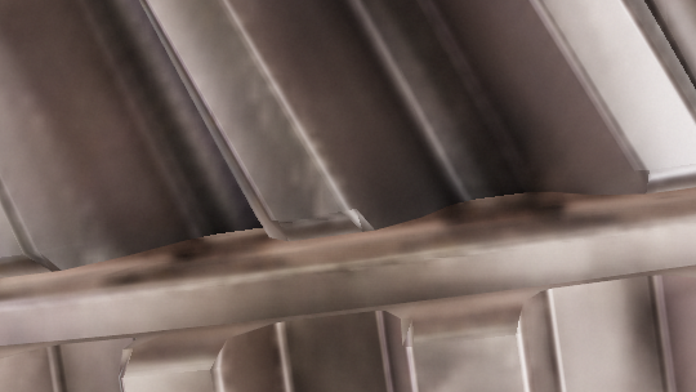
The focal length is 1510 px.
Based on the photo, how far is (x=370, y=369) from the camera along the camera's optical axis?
35 millimetres

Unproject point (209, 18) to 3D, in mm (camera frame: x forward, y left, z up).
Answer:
(34, 3, 4)

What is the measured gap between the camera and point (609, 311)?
0.03m

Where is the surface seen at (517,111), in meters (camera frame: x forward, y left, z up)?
(0.036, -0.004, 0.002)

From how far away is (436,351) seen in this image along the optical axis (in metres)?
0.03

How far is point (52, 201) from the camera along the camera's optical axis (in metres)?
0.04

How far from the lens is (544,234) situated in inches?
1.38

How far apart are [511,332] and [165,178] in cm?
1.2

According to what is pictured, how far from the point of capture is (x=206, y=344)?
0.110 feet

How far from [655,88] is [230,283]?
0.036 feet

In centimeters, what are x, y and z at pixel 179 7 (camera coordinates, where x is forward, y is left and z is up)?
(3.4, 0.4, 0.4)

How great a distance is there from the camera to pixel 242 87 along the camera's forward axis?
34mm

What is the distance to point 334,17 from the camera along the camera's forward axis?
37 mm

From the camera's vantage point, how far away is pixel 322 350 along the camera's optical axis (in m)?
0.04
